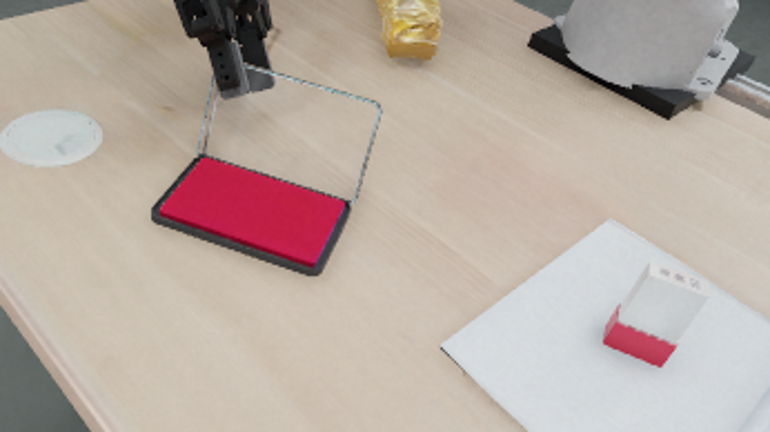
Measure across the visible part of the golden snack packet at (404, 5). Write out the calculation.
Actual span ≈ 6.6 cm
Endpoints: (378, 5), (440, 5)
Span in pixels = 440 - 378 = 62 px
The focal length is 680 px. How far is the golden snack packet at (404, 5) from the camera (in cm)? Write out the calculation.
Distance = focal length · actual span / span in pixels = 680 · 6.6 / 62 = 72.4 cm
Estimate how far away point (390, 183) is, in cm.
54.2
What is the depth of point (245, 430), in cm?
36.2
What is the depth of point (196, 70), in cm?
64.1
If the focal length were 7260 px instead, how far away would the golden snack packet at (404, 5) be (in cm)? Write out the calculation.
Distance = focal length · actual span / span in pixels = 7260 · 6.6 / 62 = 772.8 cm
